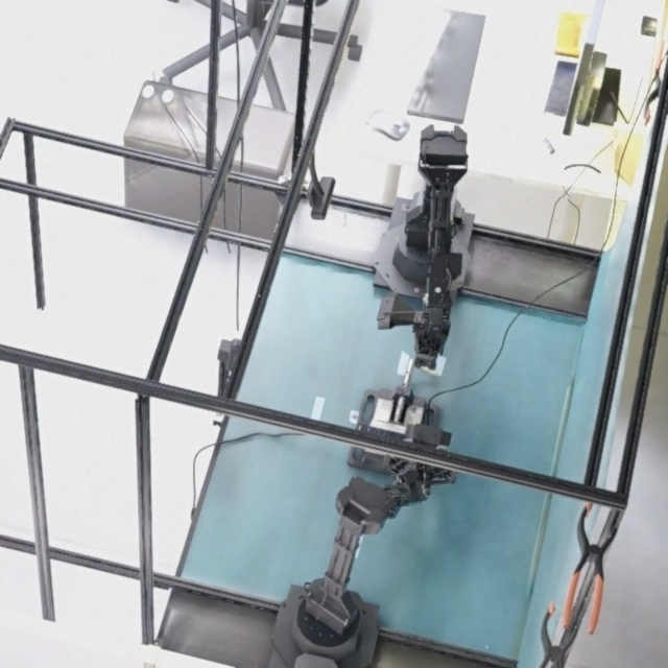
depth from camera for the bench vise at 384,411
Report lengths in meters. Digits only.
4.46
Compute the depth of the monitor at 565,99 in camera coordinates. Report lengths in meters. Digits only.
5.02
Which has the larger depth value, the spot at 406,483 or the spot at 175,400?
spot at 406,483
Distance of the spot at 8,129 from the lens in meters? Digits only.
4.82
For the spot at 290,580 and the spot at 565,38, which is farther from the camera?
spot at 565,38
